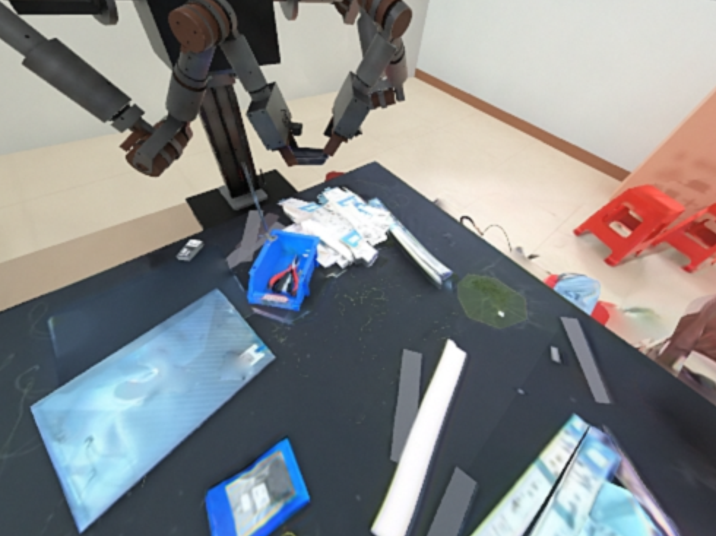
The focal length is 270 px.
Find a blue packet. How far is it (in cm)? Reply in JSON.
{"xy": [243, 510], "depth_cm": 42.3}
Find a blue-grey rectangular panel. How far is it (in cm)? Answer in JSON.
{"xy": [135, 424], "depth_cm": 47.4}
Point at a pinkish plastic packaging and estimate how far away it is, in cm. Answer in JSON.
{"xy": [662, 523], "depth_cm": 47.5}
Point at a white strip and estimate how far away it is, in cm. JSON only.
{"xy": [439, 392], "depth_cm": 57.3}
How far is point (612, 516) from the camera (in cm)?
45.7
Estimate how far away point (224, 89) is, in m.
1.025
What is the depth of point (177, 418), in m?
0.486
